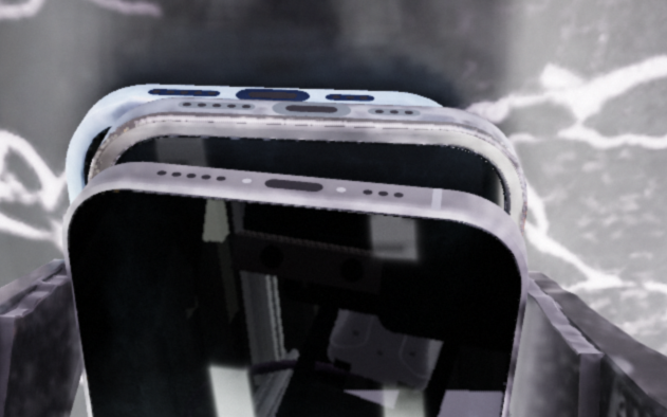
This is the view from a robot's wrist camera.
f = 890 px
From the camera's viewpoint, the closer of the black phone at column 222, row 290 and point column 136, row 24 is the black phone at column 222, row 290.
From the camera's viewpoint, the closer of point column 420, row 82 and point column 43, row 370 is point column 43, row 370.
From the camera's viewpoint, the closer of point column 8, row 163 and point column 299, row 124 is point column 299, row 124.
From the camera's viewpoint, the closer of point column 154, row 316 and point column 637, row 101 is point column 154, row 316.
